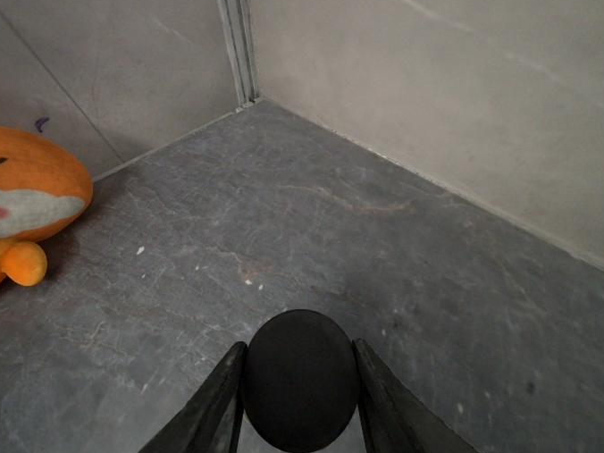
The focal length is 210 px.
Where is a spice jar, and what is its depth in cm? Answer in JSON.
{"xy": [295, 372], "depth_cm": 7.9}
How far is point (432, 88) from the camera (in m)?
0.26
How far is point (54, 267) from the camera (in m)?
0.22
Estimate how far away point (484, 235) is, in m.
0.25
